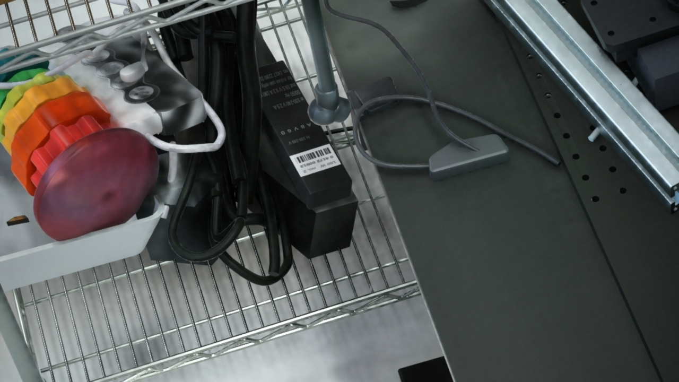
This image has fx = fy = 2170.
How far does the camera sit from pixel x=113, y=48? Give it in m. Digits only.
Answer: 2.75
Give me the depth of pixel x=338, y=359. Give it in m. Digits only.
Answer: 2.74
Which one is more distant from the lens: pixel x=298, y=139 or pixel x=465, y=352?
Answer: pixel x=298, y=139
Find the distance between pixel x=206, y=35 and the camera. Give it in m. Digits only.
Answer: 2.69
